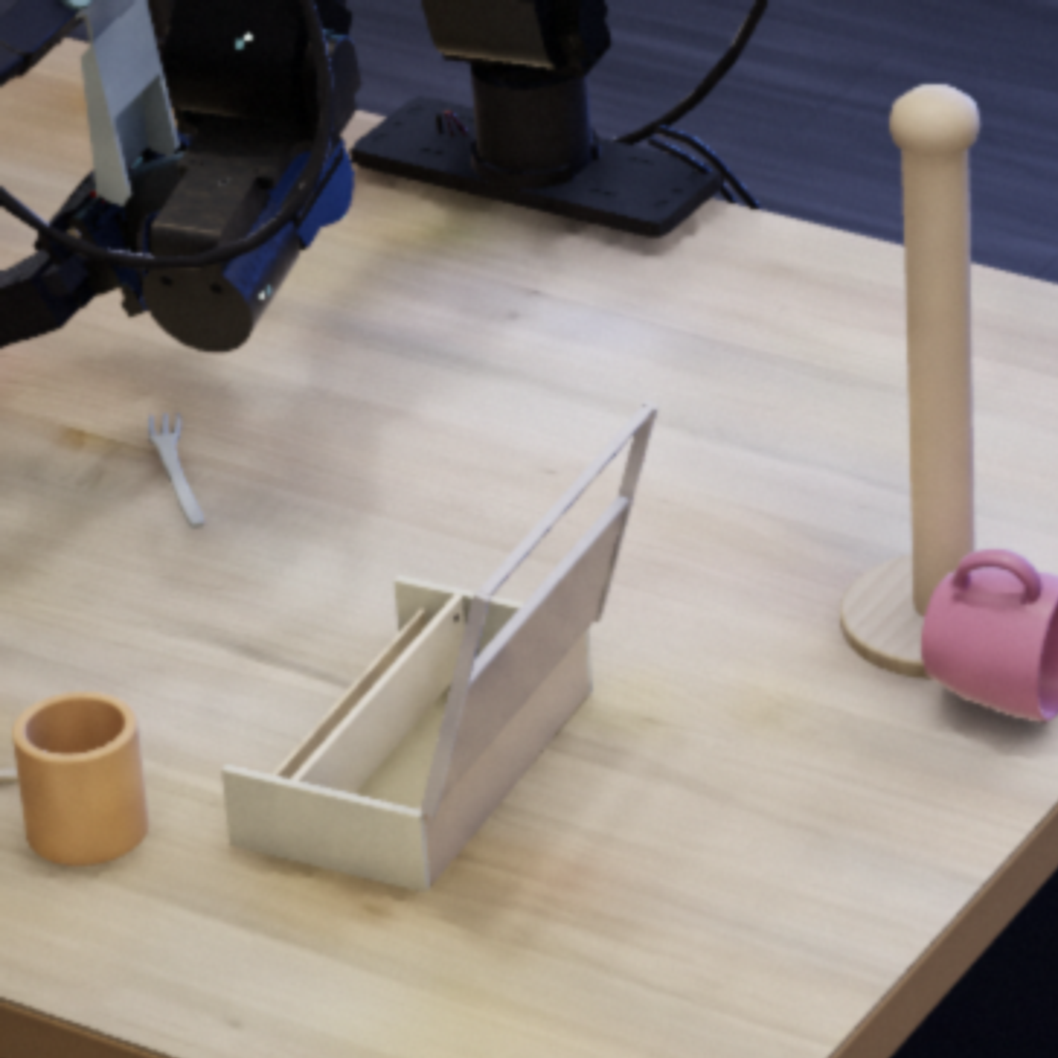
how wide is the brown cup @ (59, 745), more than 3 cm?
yes

How far are the pink cup @ (989, 614) and the wooden stand @ (940, 196) from each other? I need it in centimeters.
19

How long is it, the brown cup @ (59, 745)? I need it in centimeters.
8

Distance from the fork @ (193, 521) to the wooden box @ (402, 809)? I need it in centimeters.
33

